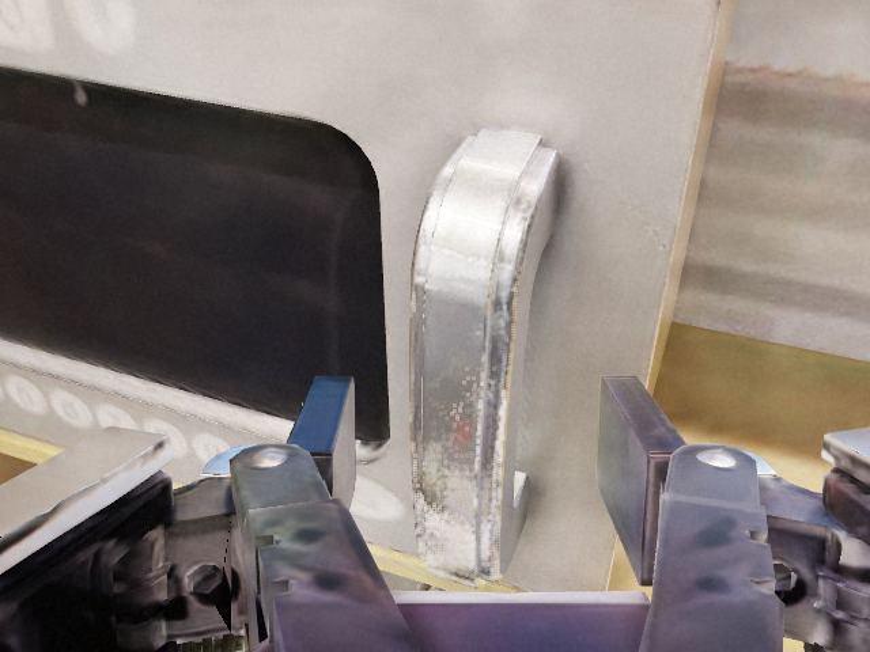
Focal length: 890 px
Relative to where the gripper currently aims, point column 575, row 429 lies 0.9 inches right and 0.6 inches down.
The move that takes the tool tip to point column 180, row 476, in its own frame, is 3.3 inches left, 2.2 inches down and 3.5 inches forward.
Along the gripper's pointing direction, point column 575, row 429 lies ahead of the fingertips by 1.2 inches.
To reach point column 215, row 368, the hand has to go left.
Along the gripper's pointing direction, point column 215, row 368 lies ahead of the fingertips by 3.1 inches.
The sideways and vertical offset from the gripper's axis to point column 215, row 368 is 2.7 inches left and 0.7 inches down.
